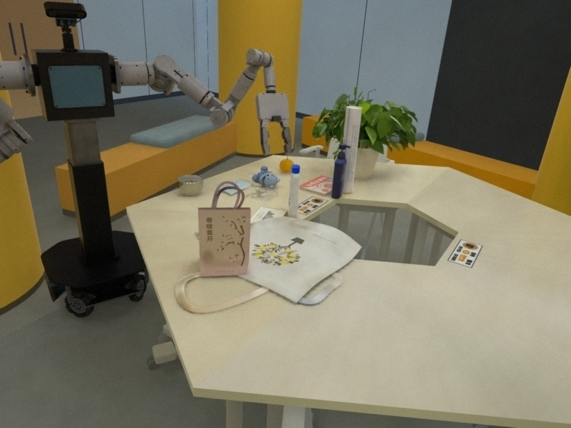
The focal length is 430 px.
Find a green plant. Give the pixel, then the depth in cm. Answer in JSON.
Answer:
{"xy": [384, 126], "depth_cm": 198.5}

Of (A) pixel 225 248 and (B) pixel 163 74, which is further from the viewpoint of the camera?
(B) pixel 163 74

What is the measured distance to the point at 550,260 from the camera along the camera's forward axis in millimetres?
1499

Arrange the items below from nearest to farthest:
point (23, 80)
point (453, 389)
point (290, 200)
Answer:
point (453, 389) → point (290, 200) → point (23, 80)

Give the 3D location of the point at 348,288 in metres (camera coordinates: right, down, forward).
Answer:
(0.186, 0.219, 1.272)

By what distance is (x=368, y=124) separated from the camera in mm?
2142

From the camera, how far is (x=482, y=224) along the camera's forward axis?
5.717 ft

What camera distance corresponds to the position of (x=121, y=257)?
2300 millimetres

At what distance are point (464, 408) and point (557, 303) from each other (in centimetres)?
58.1

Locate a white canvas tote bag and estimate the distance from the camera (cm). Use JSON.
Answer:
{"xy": [292, 247], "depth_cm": 147.2}

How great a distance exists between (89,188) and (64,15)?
2.497 ft

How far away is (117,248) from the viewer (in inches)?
93.90

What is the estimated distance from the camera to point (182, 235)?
1.520 metres

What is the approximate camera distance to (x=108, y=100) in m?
1.977

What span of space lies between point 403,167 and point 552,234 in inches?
34.49

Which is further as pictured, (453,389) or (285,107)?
(285,107)

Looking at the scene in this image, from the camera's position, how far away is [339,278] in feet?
4.309

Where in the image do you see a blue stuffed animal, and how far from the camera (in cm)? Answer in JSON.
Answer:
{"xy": [263, 177], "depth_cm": 199.7}

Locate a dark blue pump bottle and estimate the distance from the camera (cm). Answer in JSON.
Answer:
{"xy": [339, 179], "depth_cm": 187.6}

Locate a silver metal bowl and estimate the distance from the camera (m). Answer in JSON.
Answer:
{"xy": [195, 183], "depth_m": 1.828}

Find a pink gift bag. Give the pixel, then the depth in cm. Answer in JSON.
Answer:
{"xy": [230, 243], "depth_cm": 127.2}

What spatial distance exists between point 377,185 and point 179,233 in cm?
103.0

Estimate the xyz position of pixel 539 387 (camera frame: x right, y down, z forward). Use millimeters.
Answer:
(563, 384, 954)
